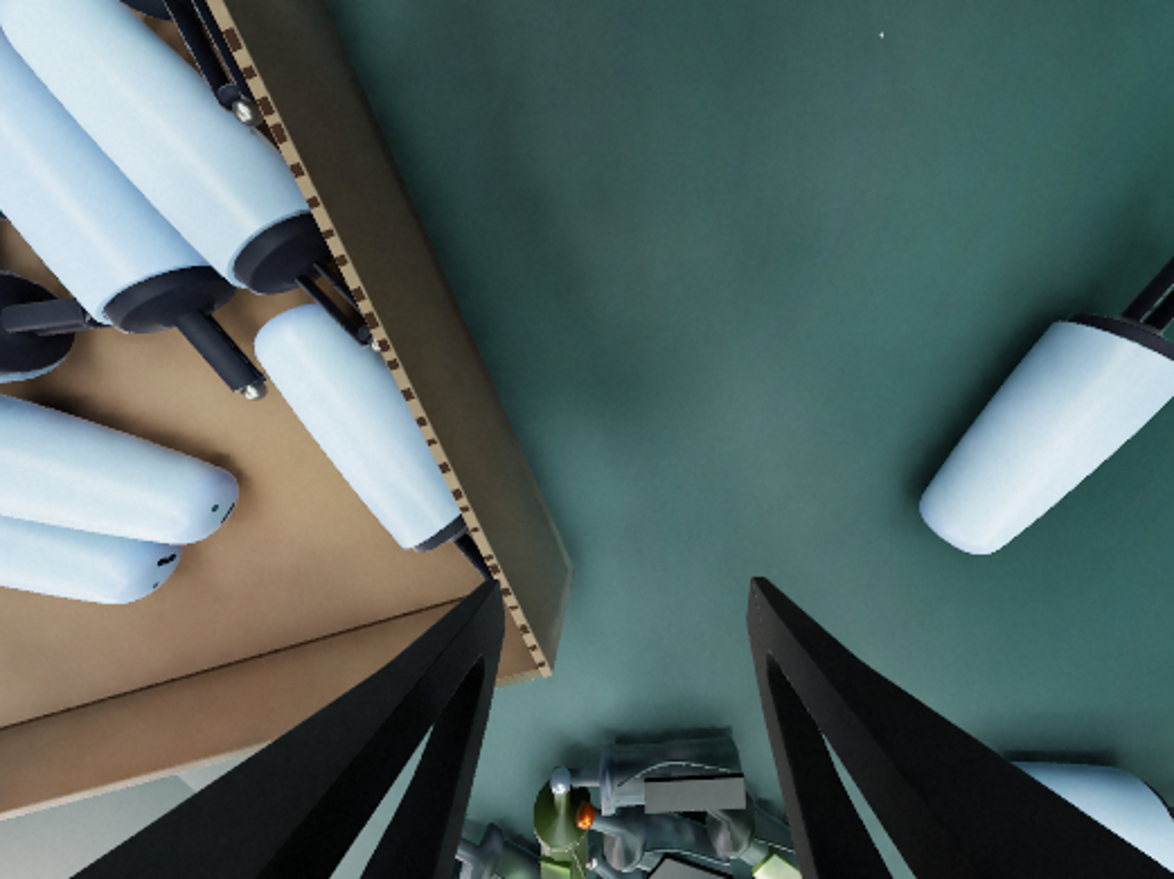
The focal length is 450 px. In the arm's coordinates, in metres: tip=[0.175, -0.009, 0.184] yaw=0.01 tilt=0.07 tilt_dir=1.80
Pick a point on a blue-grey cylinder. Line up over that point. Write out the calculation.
Blue-grey cylinder: pixel (683, 774)
Spot straight below the gripper: (631, 434)
Offset right in the image ≈ 0.025 m
Offset up in the image ≈ -0.174 m
Image right, in the arm's axes = (cos(yaw), sin(yaw)) = (cos(0.01), sin(0.01)) = (1.000, 0.010)
Image up, in the arm's axes = (-sin(yaw), cos(yaw)) = (-0.010, 1.000)
Move = offset right × image right + offset up × image up = 0.025 × (1.000, 0.010) + (-0.174) × (-0.010, 1.000) = (0.027, -0.174) m
New position = tip + move = (0.175, -0.009) + (0.027, -0.174) = (0.202, -0.183) m
Length of the move = √(0.027² + (-0.174)²) = 0.176 m
Lined up to begin with (within 0.02 m)? 0.176 ≥ 0.02, so no
